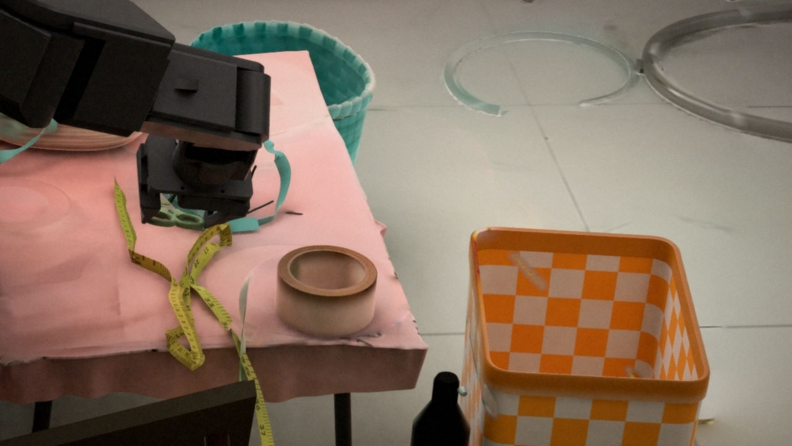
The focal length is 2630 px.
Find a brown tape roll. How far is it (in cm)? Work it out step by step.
Pixel: (329, 279)
Edge pixels: (276, 286), (375, 294)
Size in pixels = √((375 - 276)² + (294 - 286)²) = 99 px
Actual size ≈ 10.0 cm
Distance from the camera = focal length × actual size / size in pixels = 2630 × 10.0 / 99 = 265.7 cm
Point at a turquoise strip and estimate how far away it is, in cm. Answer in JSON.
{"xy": [284, 164], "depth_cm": 285.6}
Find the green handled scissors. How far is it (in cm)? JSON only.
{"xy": [176, 220], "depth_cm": 261.4}
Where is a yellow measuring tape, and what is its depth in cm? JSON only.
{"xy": [197, 358], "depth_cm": 256.9}
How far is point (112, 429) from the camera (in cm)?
227.2
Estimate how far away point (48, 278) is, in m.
2.688
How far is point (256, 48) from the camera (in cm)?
338.5
